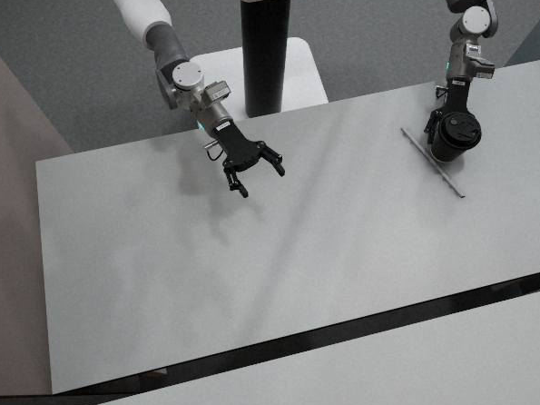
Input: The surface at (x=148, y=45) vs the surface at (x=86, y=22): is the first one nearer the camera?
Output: yes
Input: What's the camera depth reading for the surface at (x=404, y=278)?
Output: Maybe 96.1 centimeters.
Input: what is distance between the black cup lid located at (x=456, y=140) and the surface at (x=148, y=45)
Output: I get 68.2 centimeters.
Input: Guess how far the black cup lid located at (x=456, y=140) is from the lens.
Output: Looks like 95.3 centimeters.
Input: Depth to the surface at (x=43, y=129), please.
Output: 113.9 centimeters, roughly.
